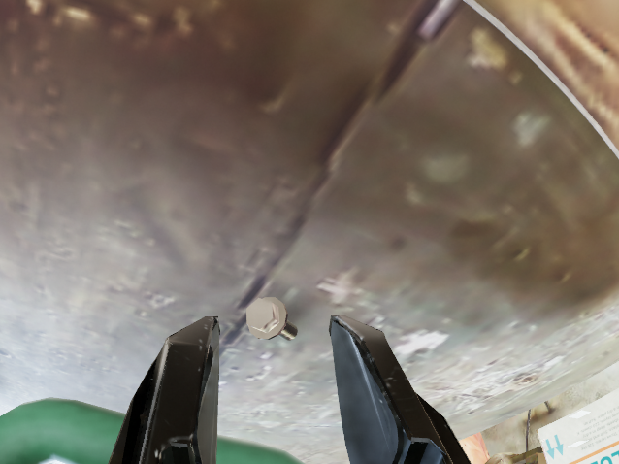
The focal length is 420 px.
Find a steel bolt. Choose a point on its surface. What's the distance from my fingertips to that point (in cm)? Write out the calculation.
Where the fingertips would meet: at (274, 325), depth: about 10.7 cm
Steel bolt: at (269, 322), depth: about 10.7 cm
Forward = object depth - fingertip depth = 10.7 - 10.7 = 0.0 cm
Right of the fingertips: about -0.1 cm
Down from the fingertips: about -0.1 cm
Distance = sqrt(forward^2 + right^2 + down^2) = sqrt(0.0^2 + (-0.1)^2 + (-0.1)^2) = 0.1 cm
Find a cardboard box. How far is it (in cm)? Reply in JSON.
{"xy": [605, 448], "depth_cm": 60.8}
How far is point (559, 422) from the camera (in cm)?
76.2
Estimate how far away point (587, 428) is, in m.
0.678
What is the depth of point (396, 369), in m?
0.069
